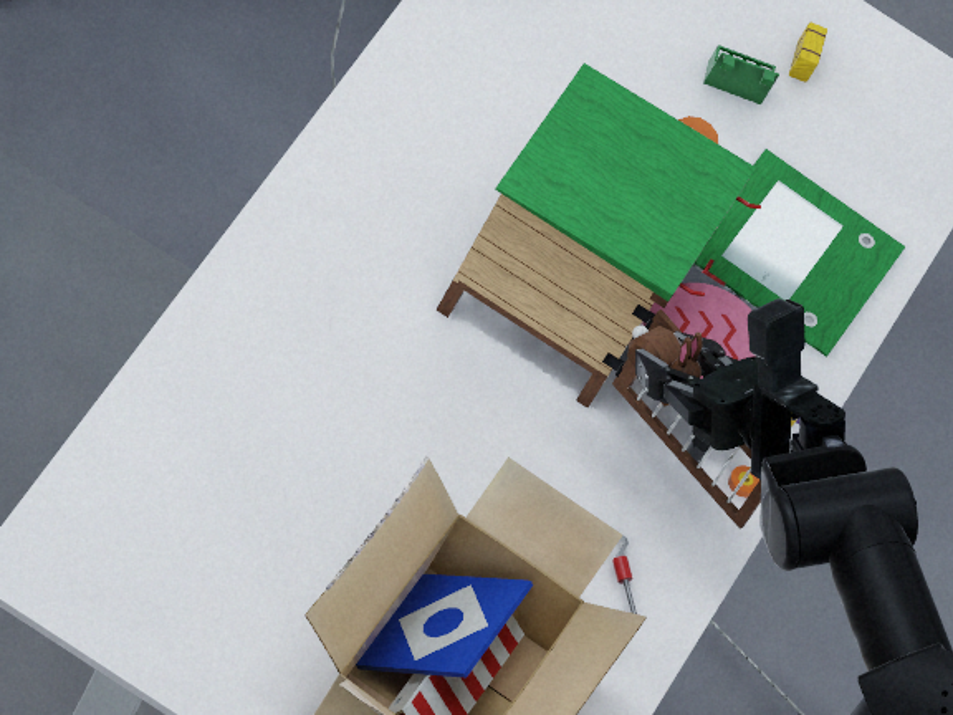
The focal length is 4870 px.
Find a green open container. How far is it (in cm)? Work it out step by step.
Location: (753, 83)
Opposite edges: (708, 63), (772, 87)
Size in pixels = √((772 − 708)² + (87 − 63)²) = 68 px
Physical size ≈ 7.2 cm
Depth = focal length × physical size / size in pixels = 4870 × 7.2 / 68 = 515.6 cm
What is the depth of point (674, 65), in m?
4.969
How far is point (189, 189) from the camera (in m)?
5.671
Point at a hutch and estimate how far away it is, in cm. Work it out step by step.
Location: (578, 255)
Opposite edges: (584, 406), (754, 167)
Size in pixels = √((754 − 584)² + (406 − 167)²) = 293 px
Physical size ≈ 28.5 cm
Depth = focal length × physical size / size in pixels = 4870 × 28.5 / 293 = 473.7 cm
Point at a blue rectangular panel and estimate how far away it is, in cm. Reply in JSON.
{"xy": [447, 618], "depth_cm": 445.4}
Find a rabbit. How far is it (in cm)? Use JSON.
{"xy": [660, 341], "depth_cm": 448.2}
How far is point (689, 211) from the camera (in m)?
4.589
